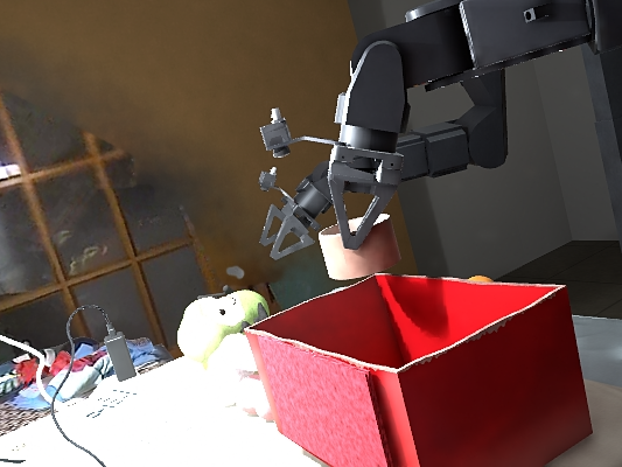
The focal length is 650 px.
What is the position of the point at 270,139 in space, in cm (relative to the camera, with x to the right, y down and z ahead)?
(-4.0, -9.1, 63.7)

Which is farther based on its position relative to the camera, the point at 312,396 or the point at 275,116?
the point at 275,116

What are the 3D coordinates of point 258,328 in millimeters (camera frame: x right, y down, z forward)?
(-56, 102, 701)

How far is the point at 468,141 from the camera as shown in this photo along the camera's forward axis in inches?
49.10

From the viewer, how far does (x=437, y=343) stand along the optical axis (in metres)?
0.712

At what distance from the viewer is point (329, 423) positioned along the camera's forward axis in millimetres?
555

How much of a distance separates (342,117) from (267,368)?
0.255 metres

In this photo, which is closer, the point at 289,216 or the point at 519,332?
the point at 519,332

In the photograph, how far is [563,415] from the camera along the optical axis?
1.747ft

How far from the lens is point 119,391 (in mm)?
905

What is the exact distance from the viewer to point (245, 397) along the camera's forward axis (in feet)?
2.527

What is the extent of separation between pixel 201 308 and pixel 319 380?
34.5 cm

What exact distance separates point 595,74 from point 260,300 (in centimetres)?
69.4

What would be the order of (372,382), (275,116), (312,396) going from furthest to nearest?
(275,116) → (312,396) → (372,382)

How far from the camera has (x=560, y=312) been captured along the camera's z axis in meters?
0.530

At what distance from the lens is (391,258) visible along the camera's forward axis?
67.5cm

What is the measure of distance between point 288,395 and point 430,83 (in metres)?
0.326

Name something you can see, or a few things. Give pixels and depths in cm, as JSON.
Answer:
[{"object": "gray charger", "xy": [116, 353], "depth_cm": 93.7}, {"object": "large red box", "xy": [411, 392], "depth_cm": 46.1}, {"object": "tape roll", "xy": [371, 262], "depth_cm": 66.4}]
